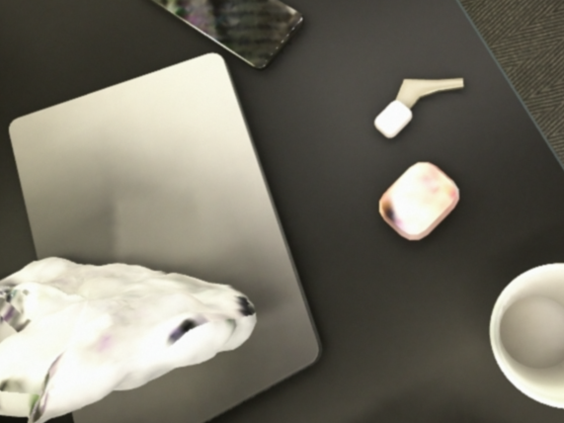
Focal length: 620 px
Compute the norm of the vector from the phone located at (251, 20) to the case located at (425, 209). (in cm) 23.7
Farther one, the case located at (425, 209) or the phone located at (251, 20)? phone
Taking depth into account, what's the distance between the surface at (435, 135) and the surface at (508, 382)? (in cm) 20.7
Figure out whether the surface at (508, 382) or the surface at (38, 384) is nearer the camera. surface at (38, 384)
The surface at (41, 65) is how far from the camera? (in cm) 61.7
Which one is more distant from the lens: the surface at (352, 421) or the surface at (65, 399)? surface at (352, 421)
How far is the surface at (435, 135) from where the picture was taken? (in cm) 51.6
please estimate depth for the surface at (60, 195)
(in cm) 56.9
